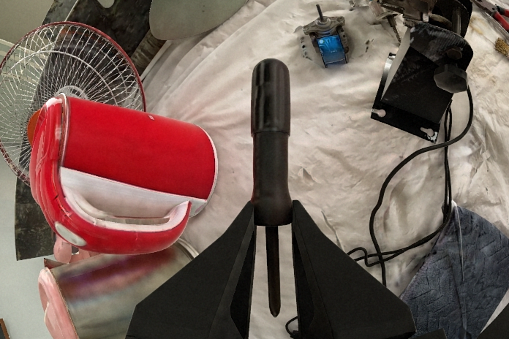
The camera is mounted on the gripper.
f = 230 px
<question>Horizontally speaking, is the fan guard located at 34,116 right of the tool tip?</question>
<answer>No</answer>
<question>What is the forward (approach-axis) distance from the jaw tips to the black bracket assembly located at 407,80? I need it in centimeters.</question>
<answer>13.2 cm</answer>
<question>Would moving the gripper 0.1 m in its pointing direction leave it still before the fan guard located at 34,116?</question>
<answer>Yes</answer>
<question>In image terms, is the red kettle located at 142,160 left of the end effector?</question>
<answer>Yes</answer>
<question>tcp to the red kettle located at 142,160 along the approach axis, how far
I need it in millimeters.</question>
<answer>112 mm</answer>
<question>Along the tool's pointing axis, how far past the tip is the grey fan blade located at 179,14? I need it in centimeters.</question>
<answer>37.0 cm</answer>
